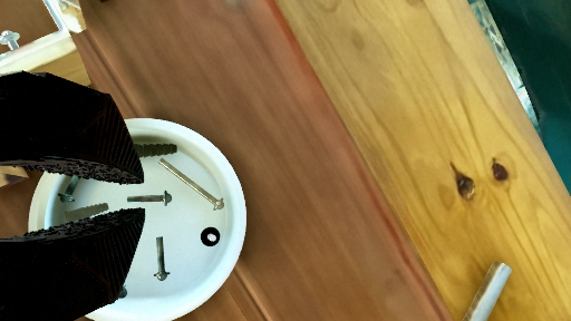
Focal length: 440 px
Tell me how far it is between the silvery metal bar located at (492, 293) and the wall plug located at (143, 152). 425 millimetres
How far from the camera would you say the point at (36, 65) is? 173 millimetres
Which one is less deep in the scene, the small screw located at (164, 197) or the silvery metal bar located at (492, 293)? The small screw
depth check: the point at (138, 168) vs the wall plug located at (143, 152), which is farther The wall plug located at (143, 152)
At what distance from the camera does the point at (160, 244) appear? 234 millimetres
